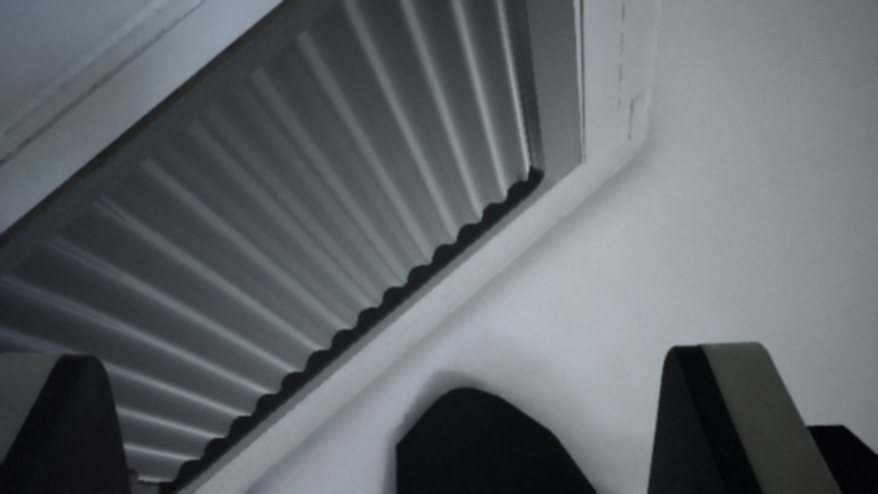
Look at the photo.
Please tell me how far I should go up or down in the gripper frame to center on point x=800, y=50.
The TCP, moving up or down in the end effector's frame to center on point x=800, y=50, needs to go 7.8 cm down.
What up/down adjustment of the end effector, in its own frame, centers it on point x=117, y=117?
For the arm to point straight at point x=117, y=117, its up/down shift in the gripper's own frame is 1.0 cm down.
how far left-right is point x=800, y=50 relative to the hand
Approximately 15.1 cm to the right.
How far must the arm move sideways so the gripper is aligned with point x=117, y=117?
About 4.9 cm to the left, I think.
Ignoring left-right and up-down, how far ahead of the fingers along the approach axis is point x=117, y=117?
About 9.3 cm along the axis.
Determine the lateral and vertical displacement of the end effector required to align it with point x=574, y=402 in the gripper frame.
The in-plane displacement from the gripper axis to point x=574, y=402 amounts to 5.6 cm to the right and 19.0 cm down.
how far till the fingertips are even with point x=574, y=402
26.0 cm from the fingertips.
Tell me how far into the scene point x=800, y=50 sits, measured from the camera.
Point x=800, y=50 sits about 42.6 cm away.
